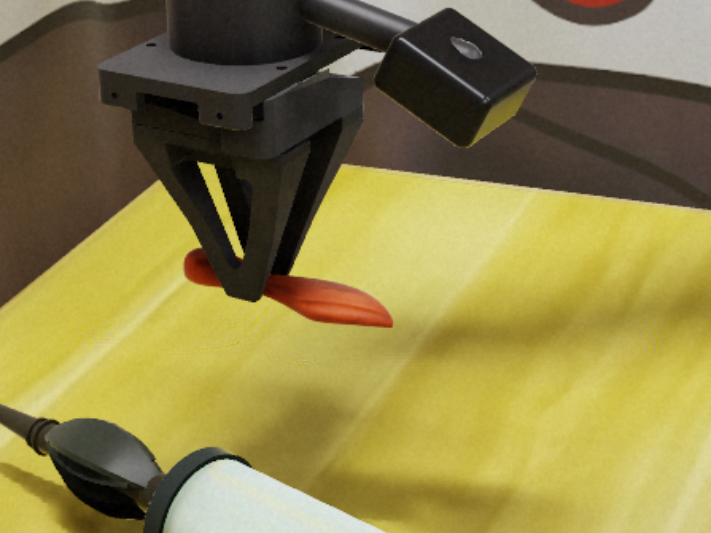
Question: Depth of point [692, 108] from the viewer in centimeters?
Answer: 101.1 cm.

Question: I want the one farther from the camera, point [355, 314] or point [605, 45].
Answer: Point [605, 45].

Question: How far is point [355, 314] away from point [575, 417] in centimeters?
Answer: 15.7 cm.

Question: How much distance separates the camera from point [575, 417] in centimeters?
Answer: 80.1 cm.

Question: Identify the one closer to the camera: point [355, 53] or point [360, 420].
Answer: Point [360, 420].

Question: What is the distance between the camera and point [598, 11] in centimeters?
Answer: 100.0 cm.

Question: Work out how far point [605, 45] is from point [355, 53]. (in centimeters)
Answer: 14.6 cm.

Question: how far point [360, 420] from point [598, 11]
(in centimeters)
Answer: 31.3 cm.

